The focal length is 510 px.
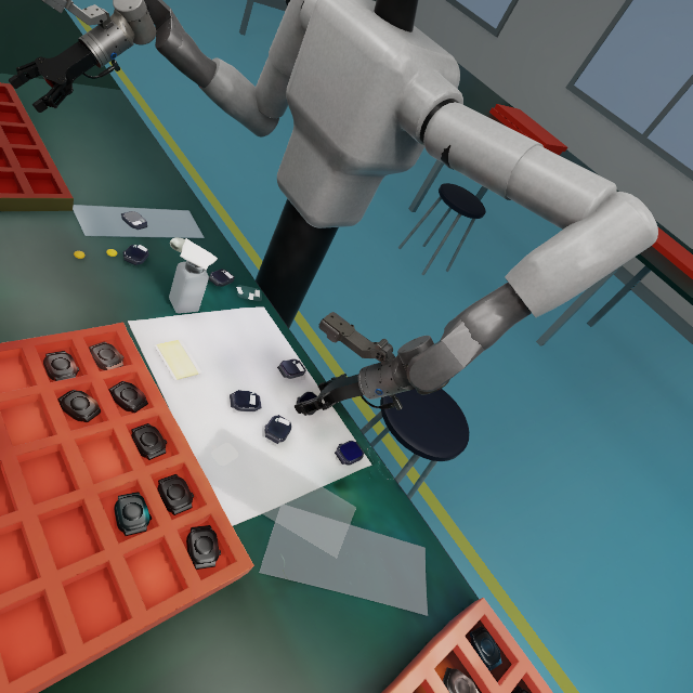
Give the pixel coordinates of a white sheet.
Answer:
(240, 357)

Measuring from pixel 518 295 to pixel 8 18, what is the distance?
5.653 ft

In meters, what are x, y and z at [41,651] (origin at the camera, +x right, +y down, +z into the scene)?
(-0.322, 0.322, 0.541)

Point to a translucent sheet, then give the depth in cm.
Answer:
(293,557), 77.1 cm

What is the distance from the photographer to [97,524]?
0.63 meters

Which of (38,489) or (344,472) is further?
(344,472)

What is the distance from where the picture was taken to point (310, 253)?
3.752ft

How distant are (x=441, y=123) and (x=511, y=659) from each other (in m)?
0.84

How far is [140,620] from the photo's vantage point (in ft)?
1.90

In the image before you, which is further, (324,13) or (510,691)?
(324,13)

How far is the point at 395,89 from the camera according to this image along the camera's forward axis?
827 mm

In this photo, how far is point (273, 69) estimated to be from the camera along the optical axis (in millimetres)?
1107

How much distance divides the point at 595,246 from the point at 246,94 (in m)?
0.86

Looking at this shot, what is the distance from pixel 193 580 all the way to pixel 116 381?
329 mm

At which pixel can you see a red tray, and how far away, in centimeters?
[443, 654], 73.9 centimeters

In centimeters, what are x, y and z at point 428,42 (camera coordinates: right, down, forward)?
(14.0, -51.9, 87.6)

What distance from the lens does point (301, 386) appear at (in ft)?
3.32

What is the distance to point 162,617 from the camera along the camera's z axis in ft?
1.96

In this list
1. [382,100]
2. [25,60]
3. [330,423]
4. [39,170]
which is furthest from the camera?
[25,60]

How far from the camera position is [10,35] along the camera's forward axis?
4.776 feet

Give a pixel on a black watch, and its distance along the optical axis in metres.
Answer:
[129, 509], 0.662 metres
